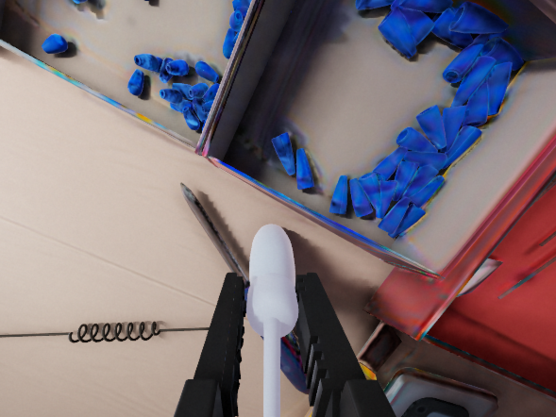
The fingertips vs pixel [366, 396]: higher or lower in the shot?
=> higher
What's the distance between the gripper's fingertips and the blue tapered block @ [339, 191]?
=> approximately 67 millimeters
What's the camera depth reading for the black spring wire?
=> approximately 140 millimeters
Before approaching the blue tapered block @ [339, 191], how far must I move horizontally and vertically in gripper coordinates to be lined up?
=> right 37 millimeters; up 21 millimeters
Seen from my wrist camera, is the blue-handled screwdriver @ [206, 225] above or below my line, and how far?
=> up 4 millimeters
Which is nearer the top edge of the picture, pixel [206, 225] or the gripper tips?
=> pixel [206, 225]
